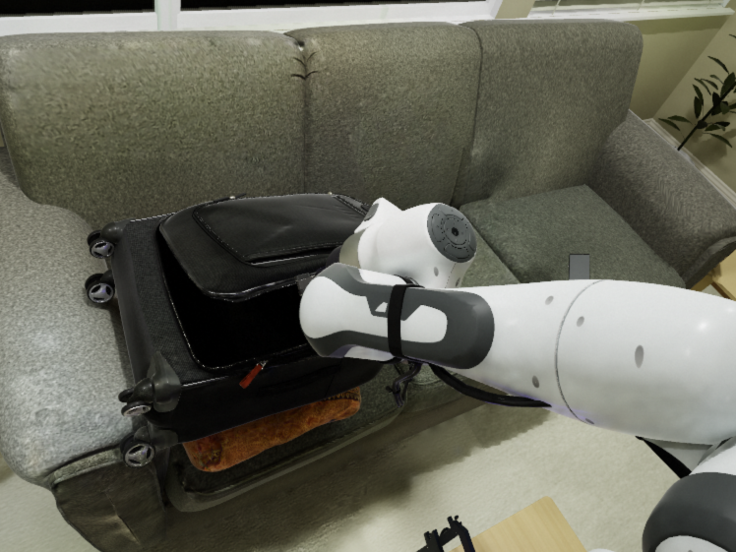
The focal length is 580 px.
- Depth to the surface at x=199, y=302, please.
1. 2.47 meters 2. 3.60 meters 3. 1.70 meters 4. 1.16 meters
- 4
- Depth to the surface at x=485, y=35, please.
1. 0.38 meters 2. 1.73 meters 3. 0.81 meters
- 2
- Depth to the surface at x=64, y=149, please.
1. 0.86 meters 2. 1.24 meters 3. 0.42 meters 4. 0.60 meters
- 2
- Depth to the surface at x=656, y=351, please.
1. 0.13 meters 2. 0.22 meters 3. 0.35 meters
- 3
